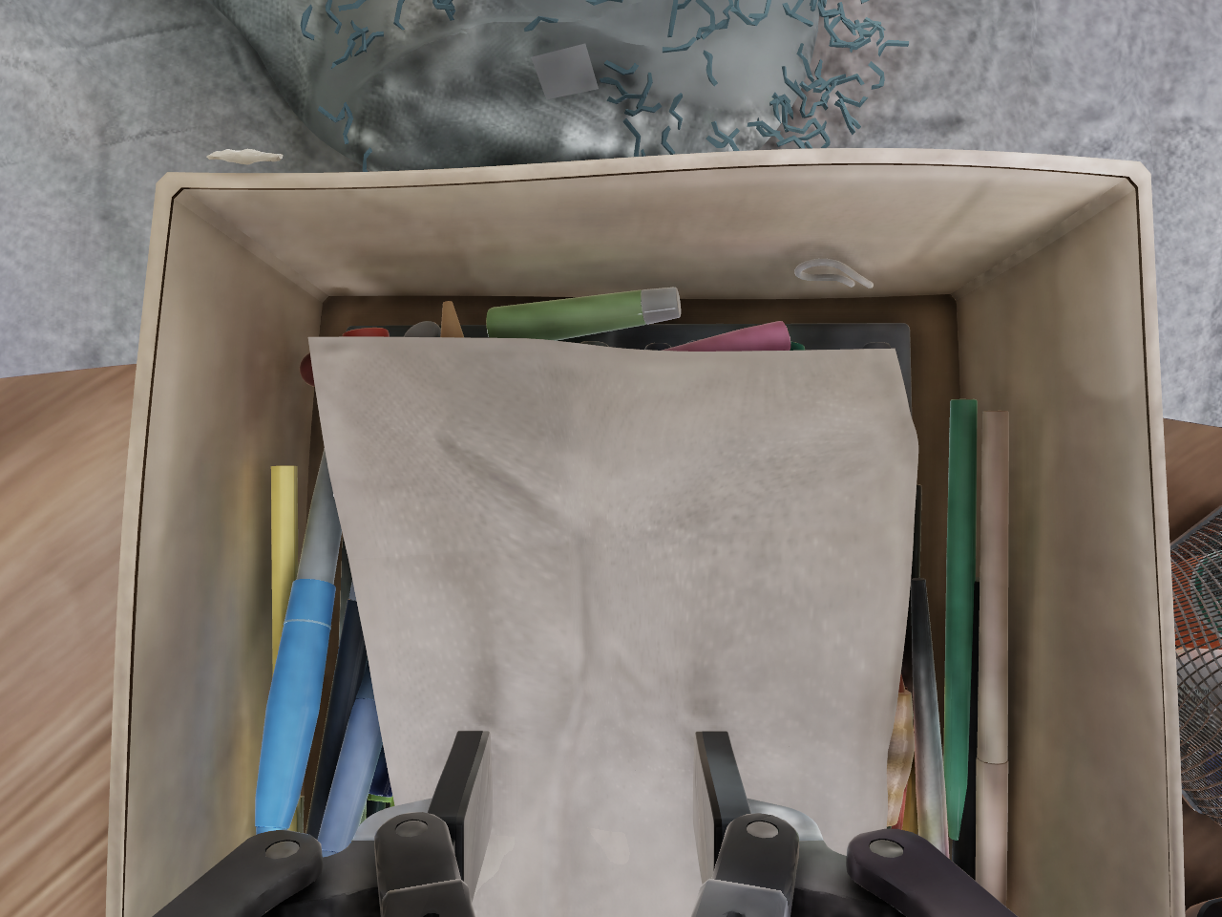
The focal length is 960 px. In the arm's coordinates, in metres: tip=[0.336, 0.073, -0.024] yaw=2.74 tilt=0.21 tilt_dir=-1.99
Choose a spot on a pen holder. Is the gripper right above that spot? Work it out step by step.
Pen holder: pixel (1189, 541)
Where the gripper would land: (594, 753)
Offset right in the image ≈ 0.172 m
Offset up in the image ≈ 0.047 m
Image right, in the arm's axes = (cos(yaw), sin(yaw)) = (cos(2.74), sin(2.74)) = (-0.920, 0.391)
Image up, in the arm's axes = (-sin(yaw), cos(yaw)) = (-0.391, -0.920)
Move = offset right × image right + offset up × image up = 0.172 × (-0.920, 0.391) + 0.047 × (-0.391, -0.920) = (-0.177, 0.024) m
Goal = tip + move = (0.336, 0.073) + (-0.177, 0.024) = (0.159, 0.097) m
Length of the move = √((-0.177)² + 0.024²) = 0.179 m
Lined up (within 0.02 m)? 0.179 ≥ 0.02, so no
